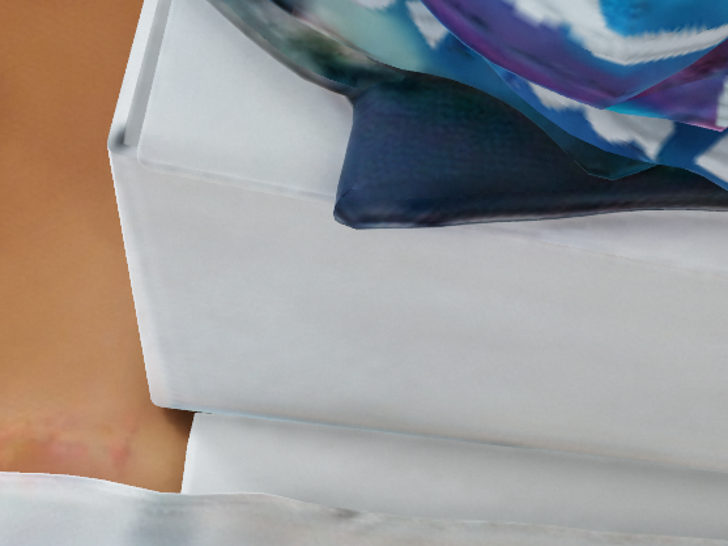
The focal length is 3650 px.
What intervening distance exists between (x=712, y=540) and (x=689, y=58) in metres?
0.184

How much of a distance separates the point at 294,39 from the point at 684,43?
4.44 inches

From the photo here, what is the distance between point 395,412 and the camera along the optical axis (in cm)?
87.0

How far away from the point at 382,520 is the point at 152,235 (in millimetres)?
94

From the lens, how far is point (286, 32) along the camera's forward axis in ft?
2.573

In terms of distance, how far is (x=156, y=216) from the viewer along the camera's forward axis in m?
0.808

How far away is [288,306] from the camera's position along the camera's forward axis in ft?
2.722

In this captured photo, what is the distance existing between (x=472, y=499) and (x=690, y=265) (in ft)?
0.415

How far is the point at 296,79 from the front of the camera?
0.796 meters

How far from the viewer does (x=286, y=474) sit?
34.50 inches

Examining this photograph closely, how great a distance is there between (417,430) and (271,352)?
4.9cm

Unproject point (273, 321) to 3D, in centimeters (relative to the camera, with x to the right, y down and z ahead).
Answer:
(-2.1, 1.1, 83.8)

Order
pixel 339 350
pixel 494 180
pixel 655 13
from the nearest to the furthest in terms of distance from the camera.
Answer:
pixel 655 13 → pixel 494 180 → pixel 339 350

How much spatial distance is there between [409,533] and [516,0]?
0.628 feet

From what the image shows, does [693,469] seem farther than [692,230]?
Yes

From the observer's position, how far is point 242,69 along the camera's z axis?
79.8 centimetres

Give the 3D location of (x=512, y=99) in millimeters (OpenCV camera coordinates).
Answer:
(31, -36, 760)

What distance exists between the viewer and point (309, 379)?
860 millimetres

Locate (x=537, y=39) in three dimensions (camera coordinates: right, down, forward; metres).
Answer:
(0.033, -0.045, 0.703)

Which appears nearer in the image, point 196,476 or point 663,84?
point 663,84

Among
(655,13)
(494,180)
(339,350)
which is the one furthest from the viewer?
(339,350)

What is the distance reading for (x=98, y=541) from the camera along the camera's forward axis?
2.769 feet

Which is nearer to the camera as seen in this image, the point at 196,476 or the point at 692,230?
the point at 692,230
